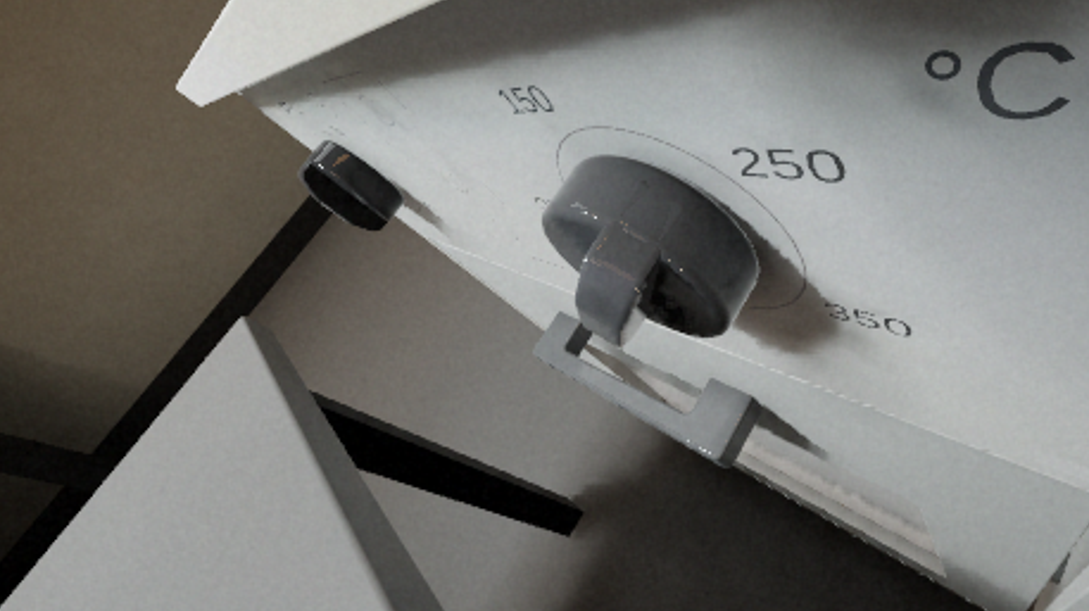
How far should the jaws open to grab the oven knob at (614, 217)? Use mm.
Around 36 millimeters.
